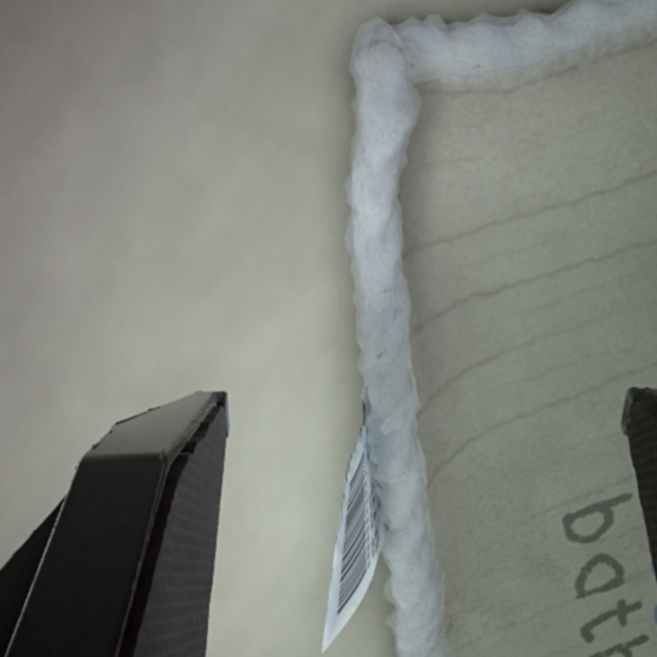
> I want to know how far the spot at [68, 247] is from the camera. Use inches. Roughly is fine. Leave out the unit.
6
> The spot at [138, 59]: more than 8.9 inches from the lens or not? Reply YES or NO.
NO
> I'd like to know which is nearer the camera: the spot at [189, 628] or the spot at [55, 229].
spot at [189, 628]
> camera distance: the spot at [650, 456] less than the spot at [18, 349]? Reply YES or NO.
YES
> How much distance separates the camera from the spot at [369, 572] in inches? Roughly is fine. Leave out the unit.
6
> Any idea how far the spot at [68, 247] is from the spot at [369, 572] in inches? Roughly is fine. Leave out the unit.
3
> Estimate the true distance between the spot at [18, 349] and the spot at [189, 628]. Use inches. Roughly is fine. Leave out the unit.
3
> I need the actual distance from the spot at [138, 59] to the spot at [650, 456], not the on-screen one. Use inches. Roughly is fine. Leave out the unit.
4
